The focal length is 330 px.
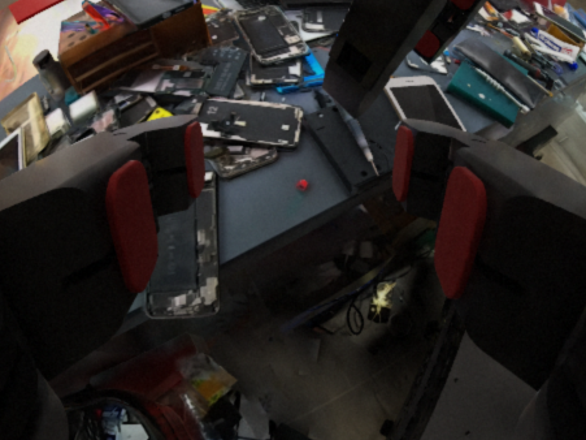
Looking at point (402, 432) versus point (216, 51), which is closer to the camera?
point (216, 51)

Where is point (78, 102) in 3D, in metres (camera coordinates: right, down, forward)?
(-0.309, -0.171, 0.378)

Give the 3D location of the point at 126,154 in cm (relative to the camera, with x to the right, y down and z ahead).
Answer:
(-4.6, -1.8, 8.1)

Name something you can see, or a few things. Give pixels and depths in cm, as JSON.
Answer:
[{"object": "yellowed case", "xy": [40, 134], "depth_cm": 35.0}]

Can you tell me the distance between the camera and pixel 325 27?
446mm

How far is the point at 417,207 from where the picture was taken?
0.448ft

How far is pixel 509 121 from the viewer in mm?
367

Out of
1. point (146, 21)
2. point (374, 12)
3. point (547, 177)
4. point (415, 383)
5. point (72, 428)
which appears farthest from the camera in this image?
point (415, 383)

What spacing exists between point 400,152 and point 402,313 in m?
0.93

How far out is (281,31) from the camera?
0.43m

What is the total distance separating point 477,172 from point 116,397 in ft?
2.70

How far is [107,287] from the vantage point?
68 millimetres

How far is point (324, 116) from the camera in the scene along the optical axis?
1.193 ft

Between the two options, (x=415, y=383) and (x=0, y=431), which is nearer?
(x=0, y=431)

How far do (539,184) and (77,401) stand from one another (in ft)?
2.89

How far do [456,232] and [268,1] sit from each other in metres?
0.57

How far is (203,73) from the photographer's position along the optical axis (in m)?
0.40

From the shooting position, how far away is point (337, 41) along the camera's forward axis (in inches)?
7.65
